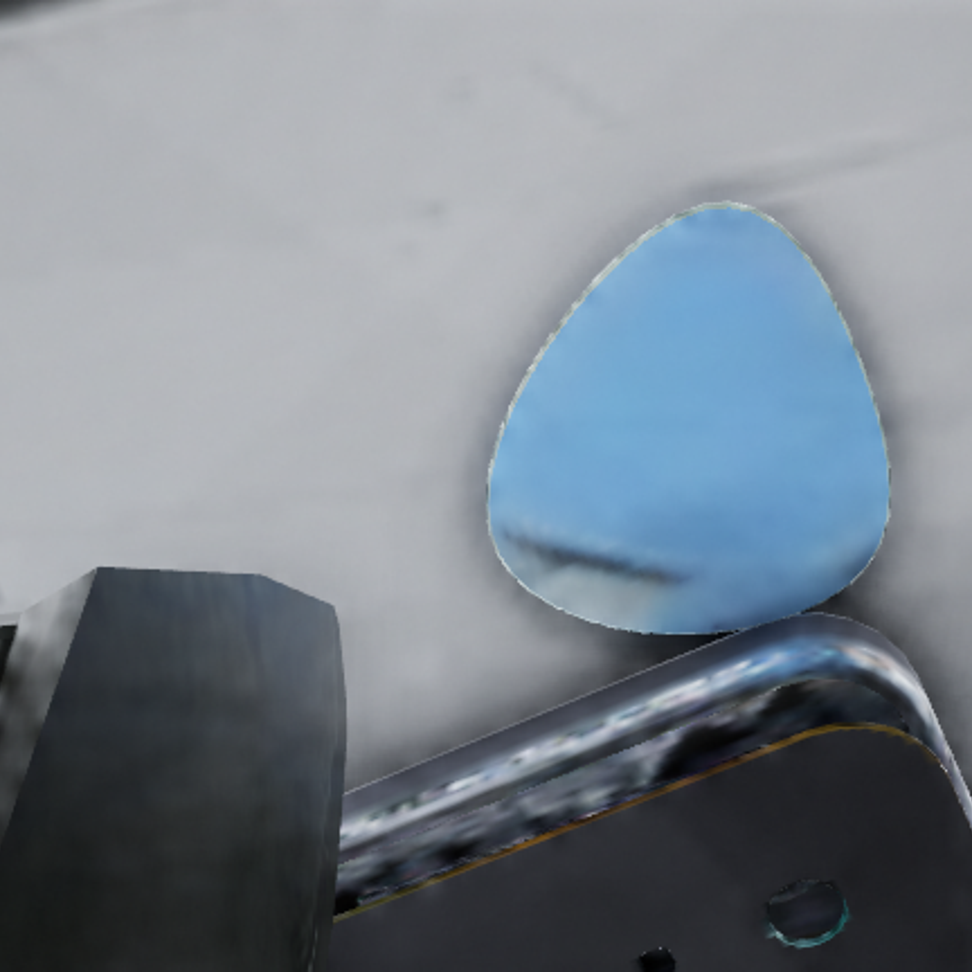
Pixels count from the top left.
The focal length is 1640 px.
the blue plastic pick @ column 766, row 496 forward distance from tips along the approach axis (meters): 0.026
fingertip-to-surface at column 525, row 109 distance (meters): 0.039
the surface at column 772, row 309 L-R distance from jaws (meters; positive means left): -0.008
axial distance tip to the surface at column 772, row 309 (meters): 0.030
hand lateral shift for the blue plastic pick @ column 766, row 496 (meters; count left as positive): -0.008
